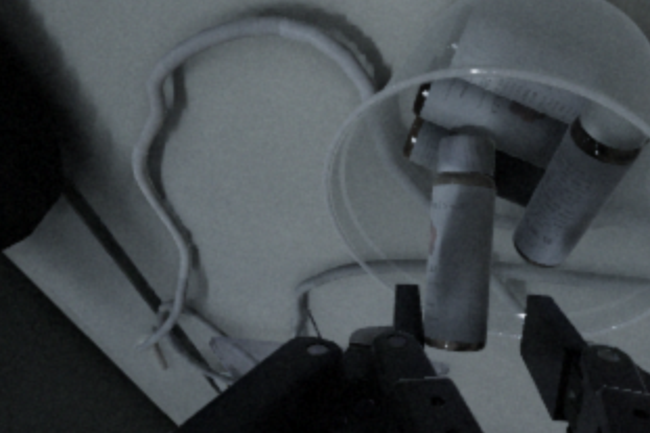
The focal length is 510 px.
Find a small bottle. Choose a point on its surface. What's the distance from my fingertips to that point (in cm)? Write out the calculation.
Where the fingertips would meet: at (469, 316), depth: about 16.9 cm
Small bottle: at (452, 298), depth: about 18.2 cm
Forward = object depth - fingertip depth = 18.2 - 16.9 = 1.3 cm
Right of the fingertips: about -0.4 cm
Down from the fingertips: about -0.4 cm
Distance = sqrt(forward^2 + right^2 + down^2) = sqrt(1.3^2 + (-0.4)^2 + (-0.4)^2) = 1.4 cm
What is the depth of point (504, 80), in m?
0.175
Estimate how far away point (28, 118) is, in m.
0.281
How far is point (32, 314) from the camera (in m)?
0.537
